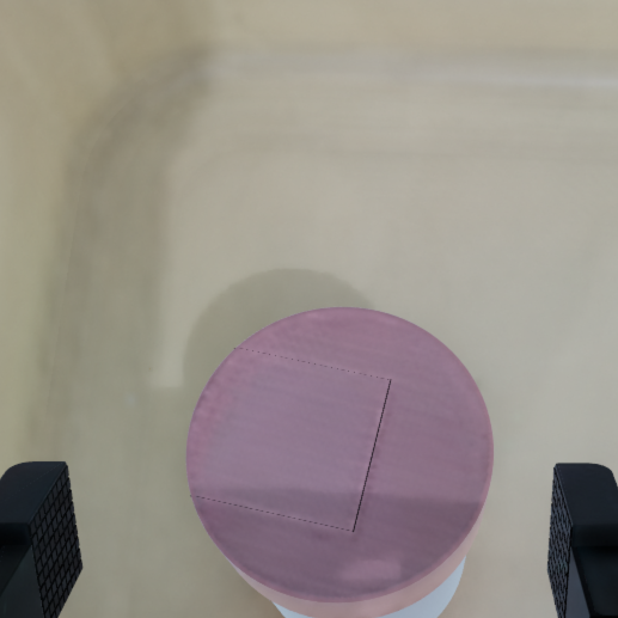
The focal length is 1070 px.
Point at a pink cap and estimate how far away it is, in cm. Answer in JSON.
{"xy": [324, 428], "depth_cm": 17.3}
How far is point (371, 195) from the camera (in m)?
0.28
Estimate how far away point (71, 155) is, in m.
0.27
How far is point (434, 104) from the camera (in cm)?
28.4
